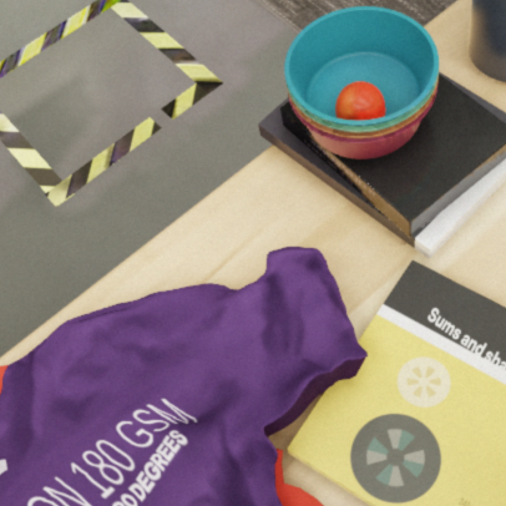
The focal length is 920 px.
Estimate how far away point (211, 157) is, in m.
2.128
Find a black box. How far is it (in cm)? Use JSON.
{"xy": [408, 193], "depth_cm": 74.9}
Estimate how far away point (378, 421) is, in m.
0.689
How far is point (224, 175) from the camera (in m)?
2.097
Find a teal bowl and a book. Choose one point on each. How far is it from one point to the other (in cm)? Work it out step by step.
Teal bowl: at (411, 70), depth ≈ 77.8 cm
Book: at (443, 229), depth ≈ 75.8 cm
Difference in the image plane ≈ 13.7 cm
Depth difference = 77.8 - 75.8 = 2.0 cm
Distance = sqrt(difference in the image plane^2 + depth difference^2) = sqrt(13.7^2 + 2.0^2) = 13.8 cm
